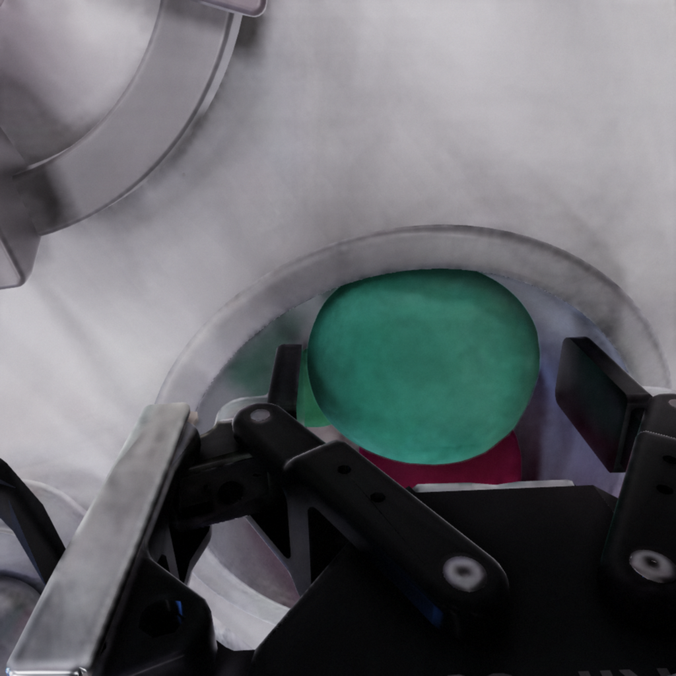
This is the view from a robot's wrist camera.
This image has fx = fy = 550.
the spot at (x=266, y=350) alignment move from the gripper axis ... left by 0.05 m, then down by 0.01 m
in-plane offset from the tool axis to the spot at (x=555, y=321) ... right by 0.05 m, then up by 0.01 m
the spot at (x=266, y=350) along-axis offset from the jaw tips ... 0.03 m
